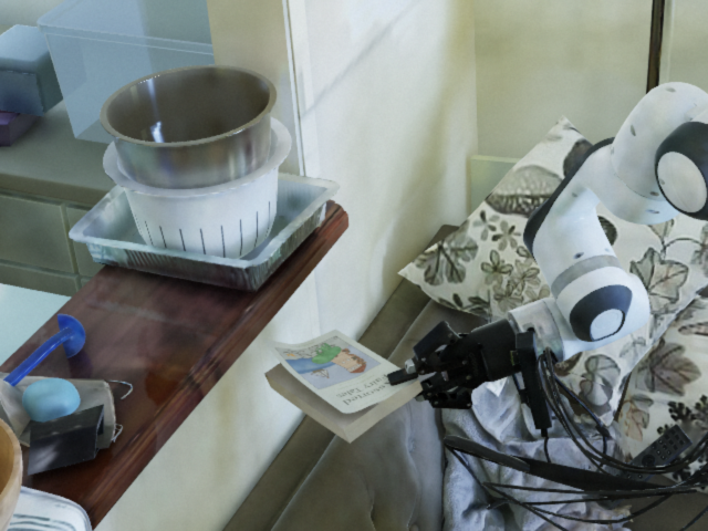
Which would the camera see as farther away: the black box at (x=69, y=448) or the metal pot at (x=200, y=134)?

the metal pot

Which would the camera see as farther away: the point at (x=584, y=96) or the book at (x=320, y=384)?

the point at (x=584, y=96)

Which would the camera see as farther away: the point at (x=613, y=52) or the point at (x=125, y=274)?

the point at (x=613, y=52)

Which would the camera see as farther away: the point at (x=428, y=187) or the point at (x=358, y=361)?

the point at (x=428, y=187)

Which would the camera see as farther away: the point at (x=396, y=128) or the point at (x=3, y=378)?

the point at (x=396, y=128)

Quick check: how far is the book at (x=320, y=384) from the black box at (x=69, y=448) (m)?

0.38 m

